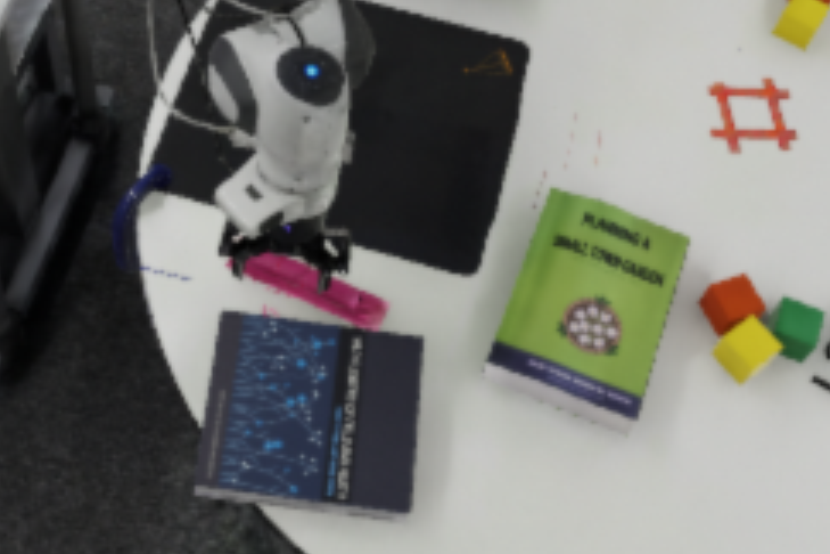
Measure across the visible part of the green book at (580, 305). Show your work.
True size: about 17.8 cm
Edges: (515, 281), (662, 336)
Size in pixels = sqrt((662 - 515)^2 + (336 - 281)^2) = 157 px
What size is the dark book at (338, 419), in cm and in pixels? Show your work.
True size: about 23.6 cm
Edges: (205, 401), (416, 430)
Size in pixels = sqrt((416 - 205)^2 + (430 - 401)^2) = 213 px
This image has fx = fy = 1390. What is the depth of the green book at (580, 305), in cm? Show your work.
Distance = focal length * true size / size in pixels = 1390 * 17.8 / 157 = 157.6 cm
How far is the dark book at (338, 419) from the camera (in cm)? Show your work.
Distance = focal length * true size / size in pixels = 1390 * 23.6 / 213 = 154.0 cm
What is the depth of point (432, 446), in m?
1.576
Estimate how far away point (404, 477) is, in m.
1.506
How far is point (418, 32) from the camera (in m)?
1.894
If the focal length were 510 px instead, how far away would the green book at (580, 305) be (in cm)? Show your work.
Distance = focal length * true size / size in pixels = 510 * 17.8 / 157 = 57.8 cm
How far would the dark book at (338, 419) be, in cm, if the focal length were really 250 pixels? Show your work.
Distance = focal length * true size / size in pixels = 250 * 23.6 / 213 = 27.7 cm
